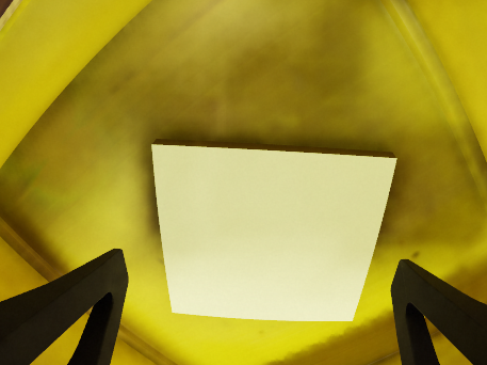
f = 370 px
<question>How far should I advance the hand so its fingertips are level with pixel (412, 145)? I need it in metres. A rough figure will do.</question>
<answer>0.02 metres</answer>
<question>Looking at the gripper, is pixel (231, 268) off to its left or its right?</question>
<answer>Left</answer>
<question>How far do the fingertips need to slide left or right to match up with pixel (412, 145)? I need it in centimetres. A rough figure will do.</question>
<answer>5 centimetres to the right</answer>
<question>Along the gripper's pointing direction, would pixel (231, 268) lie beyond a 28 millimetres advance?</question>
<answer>No</answer>
